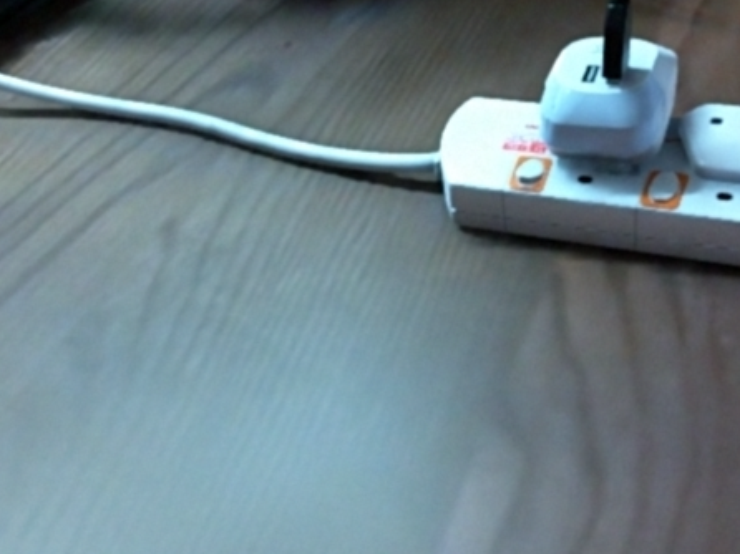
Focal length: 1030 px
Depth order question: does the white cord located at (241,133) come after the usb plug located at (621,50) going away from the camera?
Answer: Yes
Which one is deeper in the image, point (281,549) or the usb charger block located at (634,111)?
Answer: The usb charger block located at (634,111)
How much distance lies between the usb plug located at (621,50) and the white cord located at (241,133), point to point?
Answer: 7.9 in
